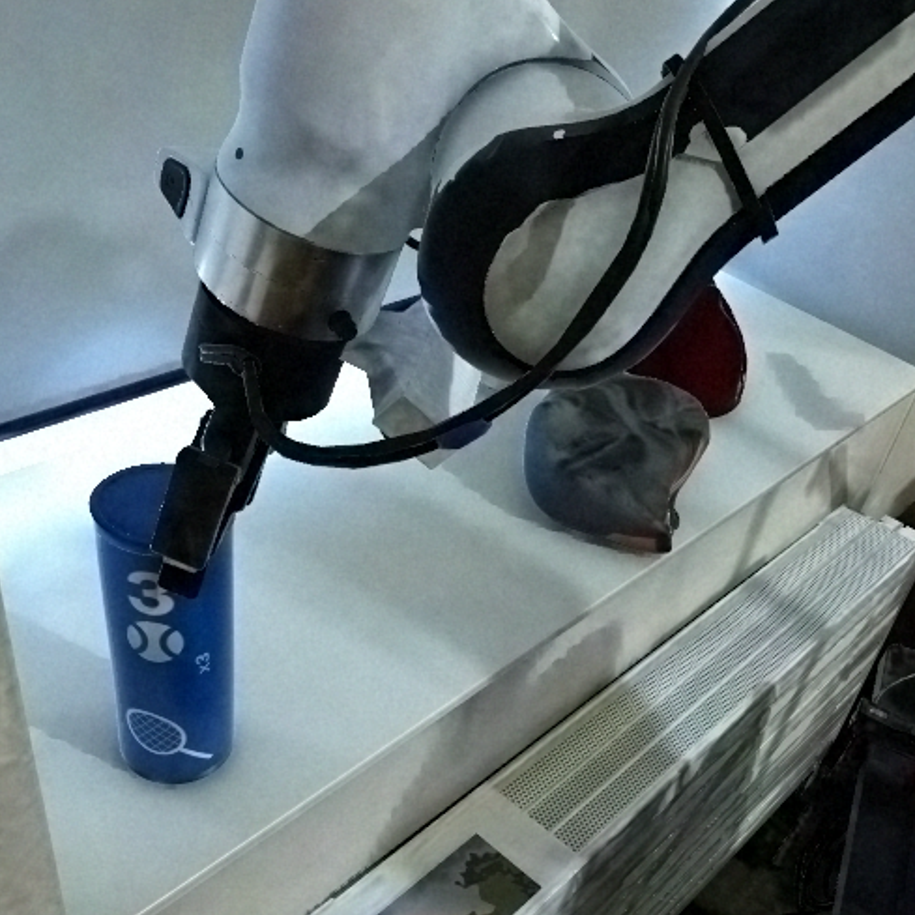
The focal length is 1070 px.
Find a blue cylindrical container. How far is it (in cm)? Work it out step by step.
Pixel: (186, 734)
Endpoints: (110, 657), (233, 652)
Apparent size = √((233 - 110)² + (657 - 652)²) = 123 px
Actual size ≈ 7.2 cm
Distance = focal length × actual size / apparent size = 1070 × 7.2 / 123 = 62.6 cm
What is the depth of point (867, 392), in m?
1.334
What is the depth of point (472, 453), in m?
1.070
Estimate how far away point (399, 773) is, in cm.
84.8
